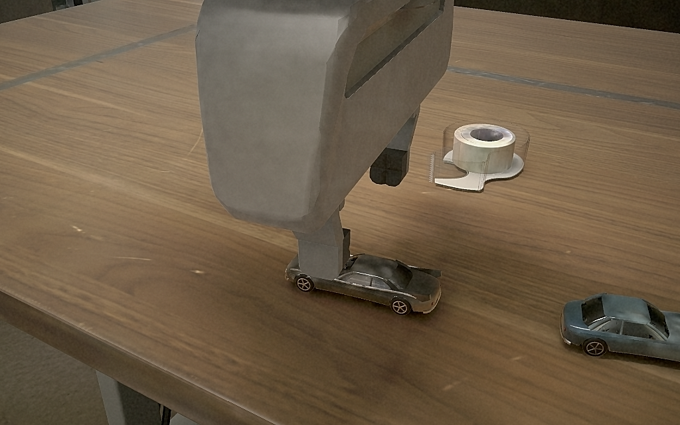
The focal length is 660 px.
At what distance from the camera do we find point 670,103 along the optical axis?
1.902 ft

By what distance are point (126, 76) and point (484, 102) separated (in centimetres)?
34.5

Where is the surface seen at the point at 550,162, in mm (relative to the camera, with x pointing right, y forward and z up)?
(152, 475, 36)

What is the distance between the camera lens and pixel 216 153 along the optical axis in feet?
0.680

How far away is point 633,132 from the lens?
1.716 ft

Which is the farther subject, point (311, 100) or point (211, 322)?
point (211, 322)

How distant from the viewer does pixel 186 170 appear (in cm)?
46.5

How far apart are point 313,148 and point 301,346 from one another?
136 millimetres

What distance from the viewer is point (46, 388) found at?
1.483 metres

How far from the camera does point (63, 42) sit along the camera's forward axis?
752 mm

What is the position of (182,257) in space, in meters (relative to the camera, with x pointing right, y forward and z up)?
(-0.087, 0.368, -0.025)

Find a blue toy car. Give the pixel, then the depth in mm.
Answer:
(619,323), 291 mm

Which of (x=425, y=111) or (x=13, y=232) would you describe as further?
(x=425, y=111)

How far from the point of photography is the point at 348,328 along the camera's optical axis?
315 millimetres

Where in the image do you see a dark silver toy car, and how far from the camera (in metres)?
(420,292), 0.322 metres

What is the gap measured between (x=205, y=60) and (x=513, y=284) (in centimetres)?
21.4

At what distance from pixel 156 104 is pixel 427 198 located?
27.8 cm

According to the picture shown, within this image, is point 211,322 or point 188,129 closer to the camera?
point 211,322

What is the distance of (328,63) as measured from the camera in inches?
7.32
